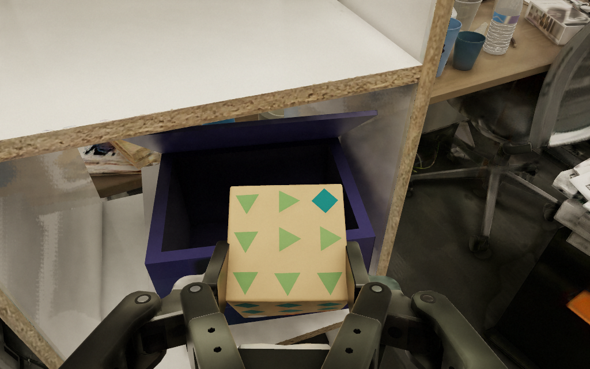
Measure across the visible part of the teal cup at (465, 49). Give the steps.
True span ≈ 6.7 cm
Opposite edges: (454, 44), (478, 56)
Span in the image = √((478 - 454)² + (56 - 44)²) = 27 px
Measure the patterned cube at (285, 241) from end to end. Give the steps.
True span ≈ 6.6 cm
Opposite edges: (284, 185), (287, 314)
Span in the image = √((287 - 284)² + (314 - 185)²) = 129 px
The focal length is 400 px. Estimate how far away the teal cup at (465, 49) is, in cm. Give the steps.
Depth = focal length · true span / span in the image = 400 · 6.7 / 27 = 99.3 cm
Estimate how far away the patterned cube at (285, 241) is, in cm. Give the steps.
Depth = focal length · true span / span in the image = 400 · 6.6 / 129 = 20.5 cm
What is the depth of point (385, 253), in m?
0.386
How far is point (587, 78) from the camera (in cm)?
114.7
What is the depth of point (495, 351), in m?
1.233
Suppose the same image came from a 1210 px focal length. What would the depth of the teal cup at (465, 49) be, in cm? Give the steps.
Depth = focal length · true span / span in the image = 1210 · 6.7 / 27 = 300.3 cm
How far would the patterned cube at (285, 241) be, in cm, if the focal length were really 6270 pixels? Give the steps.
Depth = focal length · true span / span in the image = 6270 · 6.6 / 129 = 320.8 cm
